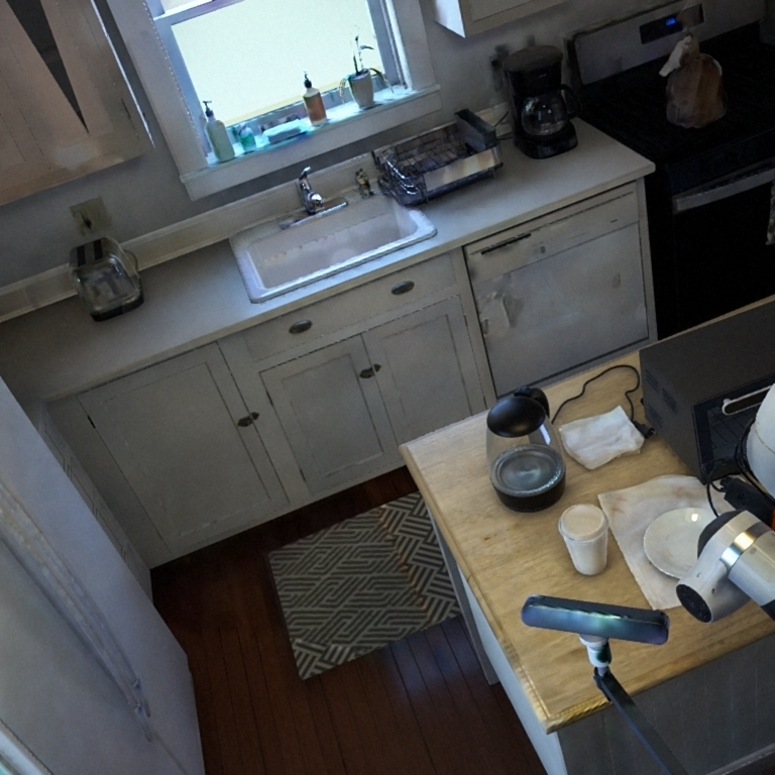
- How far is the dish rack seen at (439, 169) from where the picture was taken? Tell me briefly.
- Depth: 9.5 ft.
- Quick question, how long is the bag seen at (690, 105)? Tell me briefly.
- 0.9 ft or so.
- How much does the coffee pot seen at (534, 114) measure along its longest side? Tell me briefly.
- Best guess, 0.7 ft.
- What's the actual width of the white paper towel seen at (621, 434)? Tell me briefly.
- Probably around 0.5 ft.
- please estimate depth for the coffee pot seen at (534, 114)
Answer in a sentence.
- Its depth is about 9.8 ft.
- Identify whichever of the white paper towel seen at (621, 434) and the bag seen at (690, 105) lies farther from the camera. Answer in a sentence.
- The farther one is the bag.
